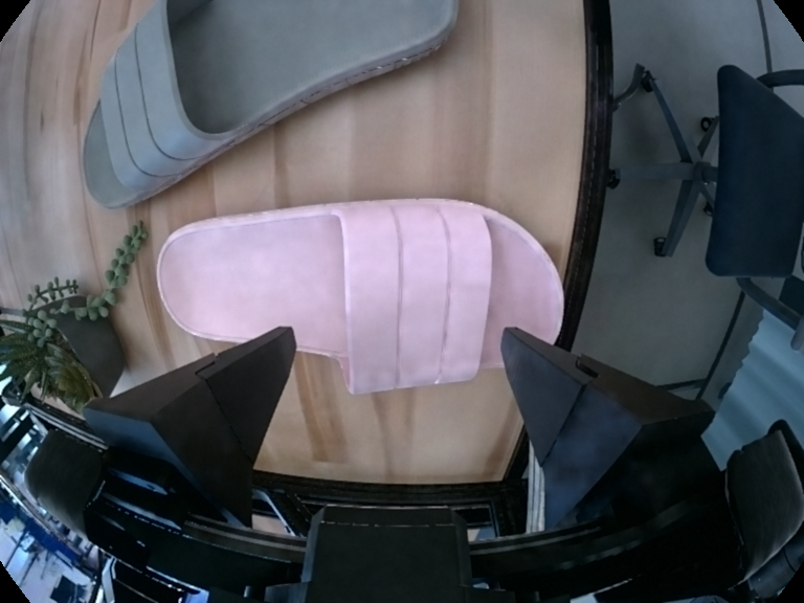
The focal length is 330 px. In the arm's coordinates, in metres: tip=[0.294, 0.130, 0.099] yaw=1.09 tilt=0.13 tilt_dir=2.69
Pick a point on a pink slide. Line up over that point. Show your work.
Pink slide: at (327, 285)
Where the gripper would land: (397, 306)
Gap right in the picture ≈ -0.039 m
Gap up in the picture ≈ -0.005 m (measured parallel to the ground, though from here the point appears above the landing spot)
Picture right, in the arm's axes = (cos(yaw), sin(yaw)) = (cos(1.09), sin(1.09)) = (0.462, 0.887)
Picture up, in the arm's axes = (-sin(yaw), cos(yaw)) = (-0.887, 0.462)
Move = gap right * picture right + gap up * picture up = -0.039 * (0.462, 0.887) + (-0.005) * (-0.887, 0.462) = (-0.014, -0.037) m
Goal = tip + move = (0.294, 0.130) + (-0.014, -0.037) = (0.280, 0.093) m
Distance to move = sqrt((-0.014)^2 + (-0.037)^2) = 0.040 m
Lined up already (within 0.02 m)? 0.040 >= 0.02, so no
